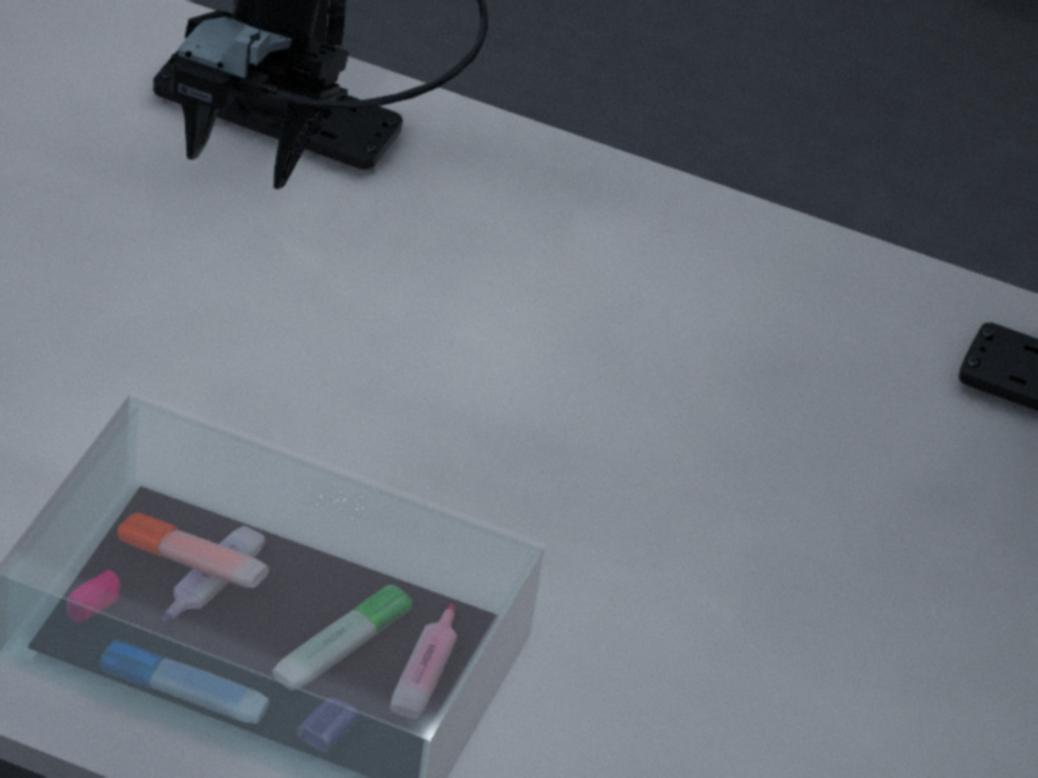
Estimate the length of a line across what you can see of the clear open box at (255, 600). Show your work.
Real size ≈ 33.6 cm
Endpoints: (34, 518), (498, 690)
Size in pixels = sqrt((498 - 34)^2 + (690 - 518)^2) = 495 px
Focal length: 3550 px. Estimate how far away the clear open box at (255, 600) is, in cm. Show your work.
Distance = focal length * real size / size in pixels = 3550 * 33.6 / 495 = 241.0 cm
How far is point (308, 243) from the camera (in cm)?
279.1
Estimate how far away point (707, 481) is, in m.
2.642
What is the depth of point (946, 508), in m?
2.649
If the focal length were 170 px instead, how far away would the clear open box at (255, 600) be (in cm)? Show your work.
Distance = focal length * real size / size in pixels = 170 * 33.6 / 495 = 11.5 cm
